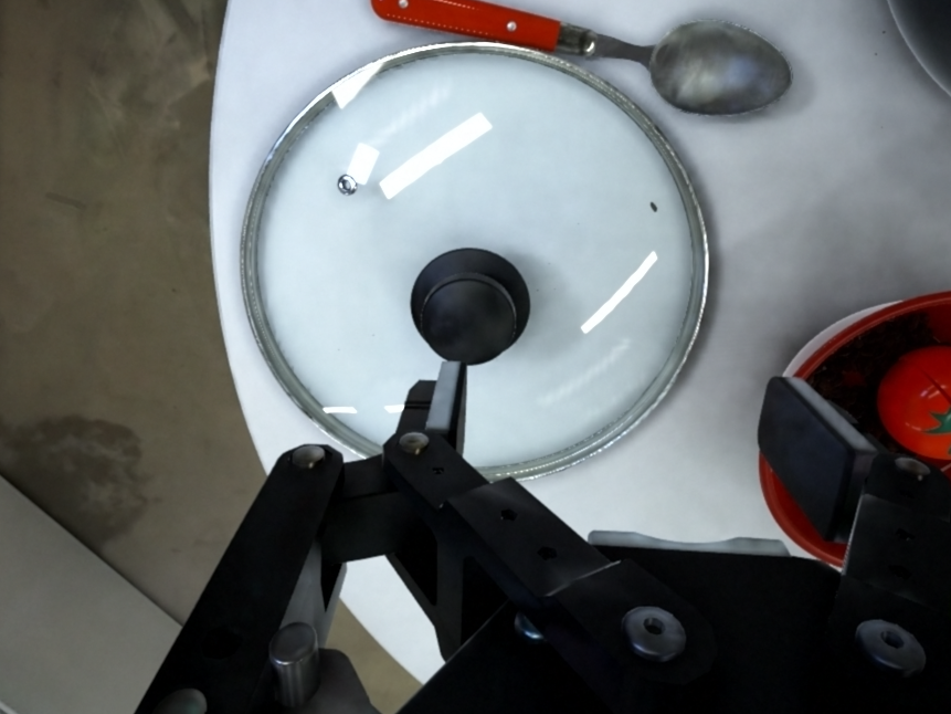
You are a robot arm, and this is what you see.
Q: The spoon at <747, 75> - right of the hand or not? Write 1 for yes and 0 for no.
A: 1
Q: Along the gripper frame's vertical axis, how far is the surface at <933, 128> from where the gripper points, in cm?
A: 5.5 cm up
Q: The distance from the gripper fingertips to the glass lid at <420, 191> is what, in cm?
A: 16.0 cm
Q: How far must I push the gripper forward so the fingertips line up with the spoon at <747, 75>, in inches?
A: 6.2 in
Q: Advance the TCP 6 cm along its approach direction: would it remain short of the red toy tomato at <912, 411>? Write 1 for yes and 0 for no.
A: 1
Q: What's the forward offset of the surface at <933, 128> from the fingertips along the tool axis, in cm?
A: 17.0 cm
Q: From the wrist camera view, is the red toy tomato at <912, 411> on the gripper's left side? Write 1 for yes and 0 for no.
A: 0
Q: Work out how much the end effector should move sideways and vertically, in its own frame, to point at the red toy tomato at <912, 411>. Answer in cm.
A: 17.7 cm right; 7.9 cm down
